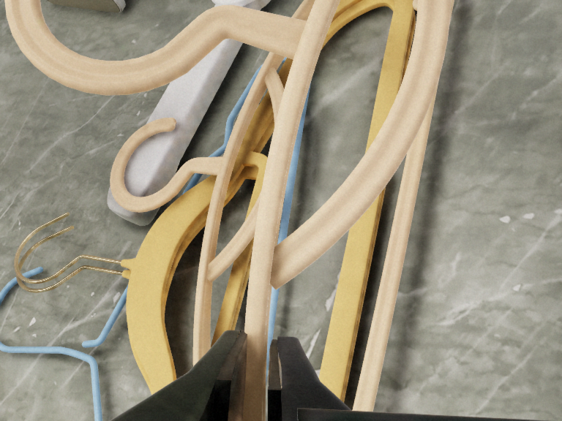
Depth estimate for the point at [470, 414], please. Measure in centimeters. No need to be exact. 26 centimeters
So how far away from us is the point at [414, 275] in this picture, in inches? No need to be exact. 12 inches
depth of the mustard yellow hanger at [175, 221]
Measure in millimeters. 346 millimeters
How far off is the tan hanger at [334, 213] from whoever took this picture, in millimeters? 148 millimeters
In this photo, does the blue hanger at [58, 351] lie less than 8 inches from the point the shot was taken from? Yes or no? No
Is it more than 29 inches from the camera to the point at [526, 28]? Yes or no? No
